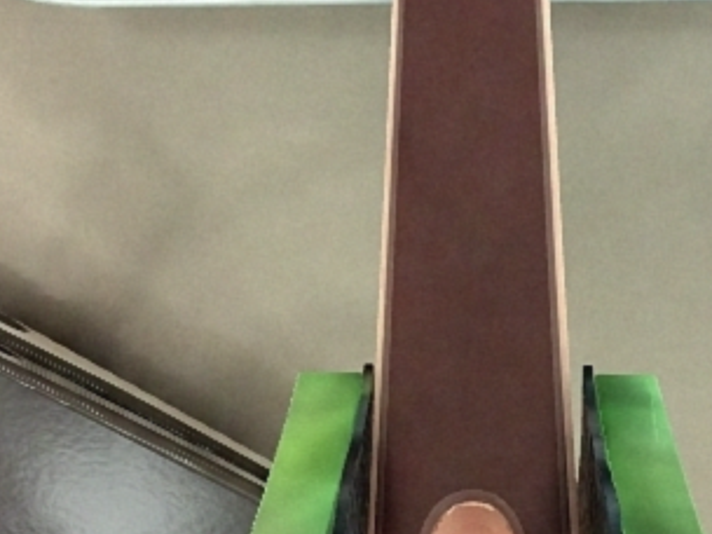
[request] What distance separates pixel (678, 155) from the camera? Report lengths in m. Tell me briefly.
[reply] Maybe 0.25 metres.
[request] Is pixel (436, 139) nearer to the point the photo was taken from than pixel (223, 354)? True or false?
[reply] True
[request] How far is pixel (678, 155) from pixel (415, 17)? Report lengths in m. Tell me briefly.
[reply] Around 0.13 metres, point to point.
[request] Does pixel (645, 223) fall at a range of less than 0.2 metres from the camera? True or false?
[reply] False
[request] Range to pixel (415, 17)? Report lengths in m. Tell me briefly.
[reply] Around 0.14 metres.
[request] What depth does the camera see pixel (685, 457) at? Report lengths in m. Answer in a sentence.
[reply] It's 0.30 metres away.
